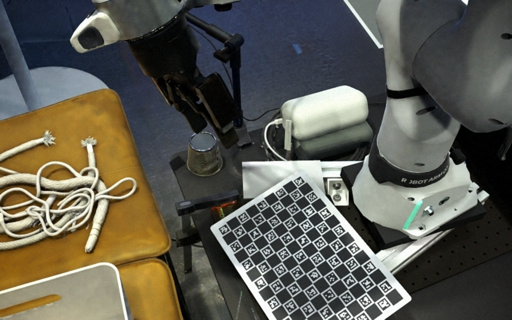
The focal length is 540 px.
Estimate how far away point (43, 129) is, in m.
1.147
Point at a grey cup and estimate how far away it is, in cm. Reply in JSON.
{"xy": [201, 157], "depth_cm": 103.7}
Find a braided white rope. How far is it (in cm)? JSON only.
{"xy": [26, 146], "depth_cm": 111.6}
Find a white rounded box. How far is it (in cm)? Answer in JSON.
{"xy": [326, 125], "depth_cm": 106.1}
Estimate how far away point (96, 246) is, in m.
0.966
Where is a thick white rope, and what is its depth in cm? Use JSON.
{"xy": [77, 182], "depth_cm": 104.8}
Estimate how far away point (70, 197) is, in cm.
102.7
